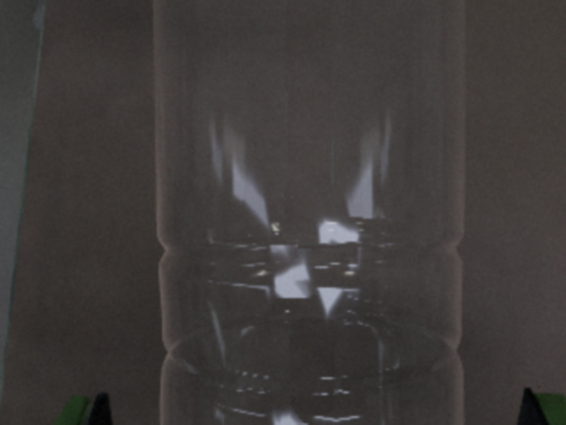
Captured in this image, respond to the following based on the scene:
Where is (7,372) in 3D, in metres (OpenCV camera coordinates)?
(-0.085, 0.050, 0.185)

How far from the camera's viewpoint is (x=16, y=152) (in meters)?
1.058

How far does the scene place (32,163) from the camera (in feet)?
0.594

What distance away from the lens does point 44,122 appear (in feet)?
0.591

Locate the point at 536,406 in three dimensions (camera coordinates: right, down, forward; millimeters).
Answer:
(49, 37, 111)

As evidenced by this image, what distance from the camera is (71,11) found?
0.178m

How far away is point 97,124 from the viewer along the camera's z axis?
17.9 cm

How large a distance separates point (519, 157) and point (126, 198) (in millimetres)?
121

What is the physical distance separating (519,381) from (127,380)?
0.398 ft

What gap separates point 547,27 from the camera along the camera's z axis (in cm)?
17.2

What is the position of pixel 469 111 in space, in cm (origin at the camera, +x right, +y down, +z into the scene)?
(5.7, -3.1, 17.4)

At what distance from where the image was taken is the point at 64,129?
0.180 metres

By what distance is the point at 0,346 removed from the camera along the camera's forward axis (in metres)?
1.081

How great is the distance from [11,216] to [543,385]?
1055 millimetres

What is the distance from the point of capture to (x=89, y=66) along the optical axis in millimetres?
179
